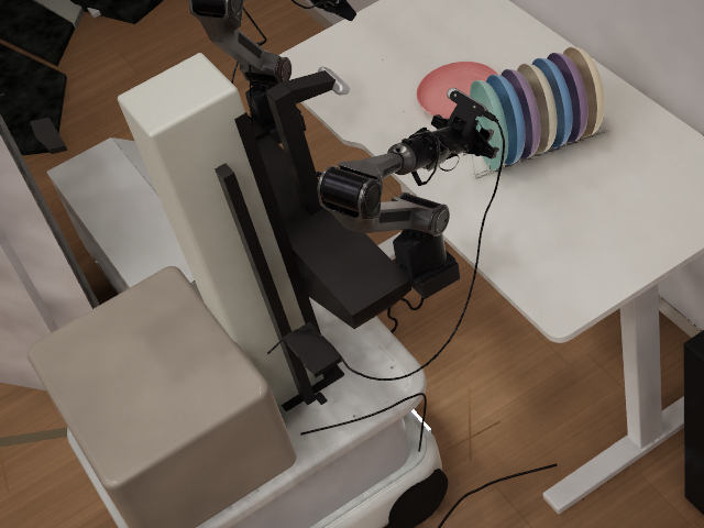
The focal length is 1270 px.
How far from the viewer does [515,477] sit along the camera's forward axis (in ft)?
10.330

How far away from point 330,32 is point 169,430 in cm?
122.3

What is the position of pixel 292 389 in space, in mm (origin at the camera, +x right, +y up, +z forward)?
(-135, -283, 2858)

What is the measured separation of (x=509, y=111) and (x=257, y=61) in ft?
1.829

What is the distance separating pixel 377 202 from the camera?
2142 mm

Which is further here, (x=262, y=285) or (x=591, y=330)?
(x=591, y=330)

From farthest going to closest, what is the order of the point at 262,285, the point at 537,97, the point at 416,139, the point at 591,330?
1. the point at 591,330
2. the point at 537,97
3. the point at 262,285
4. the point at 416,139

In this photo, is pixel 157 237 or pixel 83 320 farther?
pixel 157 237

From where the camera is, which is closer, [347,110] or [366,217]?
[366,217]

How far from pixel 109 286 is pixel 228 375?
1.372 meters

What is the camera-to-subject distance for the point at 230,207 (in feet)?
7.967

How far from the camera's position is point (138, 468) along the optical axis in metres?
2.496

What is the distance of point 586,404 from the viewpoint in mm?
3254

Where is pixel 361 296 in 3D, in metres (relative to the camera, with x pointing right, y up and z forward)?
(0.018, -0.063, 2.476)

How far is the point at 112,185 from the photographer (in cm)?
360.7

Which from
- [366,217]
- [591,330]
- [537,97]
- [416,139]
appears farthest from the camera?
[591,330]

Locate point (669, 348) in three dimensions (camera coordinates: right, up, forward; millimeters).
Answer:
(830, -220, 3322)

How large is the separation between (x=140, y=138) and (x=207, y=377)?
0.548 meters

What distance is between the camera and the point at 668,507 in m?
3.012

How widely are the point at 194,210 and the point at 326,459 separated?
2.242ft

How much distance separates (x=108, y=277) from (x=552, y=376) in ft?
4.420

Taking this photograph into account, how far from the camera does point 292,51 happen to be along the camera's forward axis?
3252mm

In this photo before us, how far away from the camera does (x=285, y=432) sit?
268.1 centimetres
